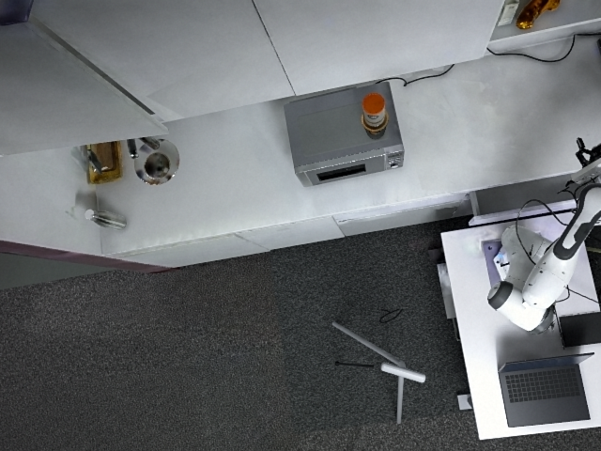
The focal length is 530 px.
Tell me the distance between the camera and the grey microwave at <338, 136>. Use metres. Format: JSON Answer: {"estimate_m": 2.07}
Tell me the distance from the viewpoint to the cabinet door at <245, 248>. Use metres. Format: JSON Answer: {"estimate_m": 2.85}
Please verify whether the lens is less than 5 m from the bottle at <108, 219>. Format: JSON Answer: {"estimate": true}
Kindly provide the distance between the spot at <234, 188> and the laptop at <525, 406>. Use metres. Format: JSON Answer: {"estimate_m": 1.56}
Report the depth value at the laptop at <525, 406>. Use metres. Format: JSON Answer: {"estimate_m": 2.20}
